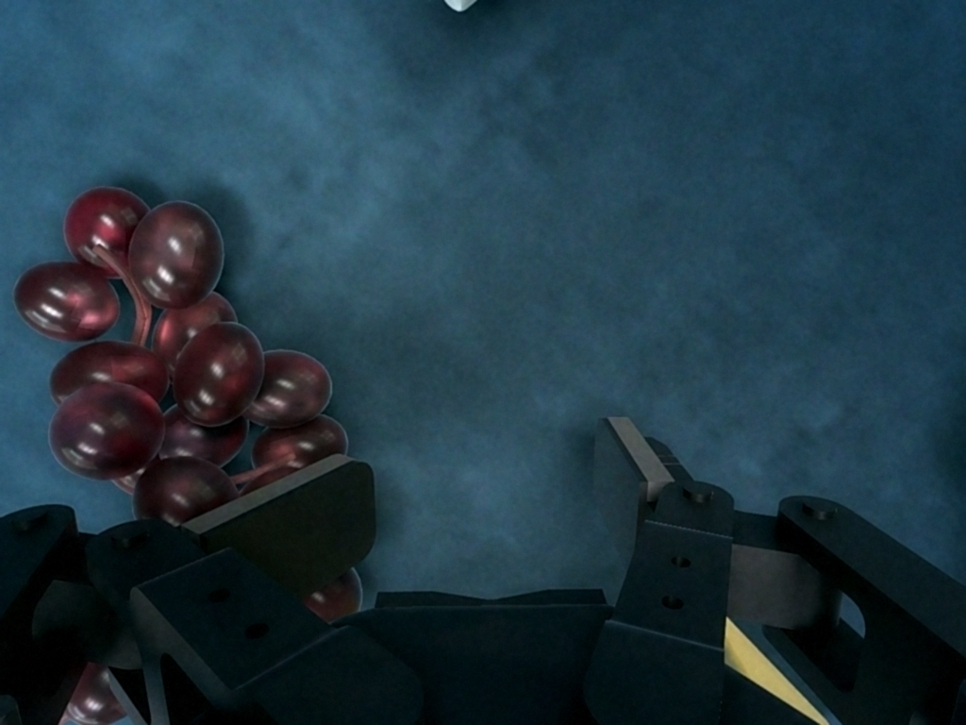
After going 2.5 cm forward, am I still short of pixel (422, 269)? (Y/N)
N.
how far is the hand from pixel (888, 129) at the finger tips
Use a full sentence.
Distance from the claw tips to pixel (888, 129) is estimated at 12.3 cm.
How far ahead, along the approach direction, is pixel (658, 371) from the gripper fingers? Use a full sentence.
The forward distance from the fingertips along the gripper's pointing direction to pixel (658, 371) is 1.4 cm.
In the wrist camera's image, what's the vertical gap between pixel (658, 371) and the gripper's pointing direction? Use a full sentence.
In the wrist view, the vertical jog that puts the tool tip in line with pixel (658, 371) is 1.7 cm up.
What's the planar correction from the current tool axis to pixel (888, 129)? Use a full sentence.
The sideways and vertical offset from the gripper's axis to pixel (888, 129) is 9.6 cm right and 7.6 cm up.
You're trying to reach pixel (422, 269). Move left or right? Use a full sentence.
Relative to my fingers, pixel (422, 269) is on my left.
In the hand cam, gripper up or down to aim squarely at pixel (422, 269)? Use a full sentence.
To face pixel (422, 269) head-on, the arm should shift in its camera frame up.
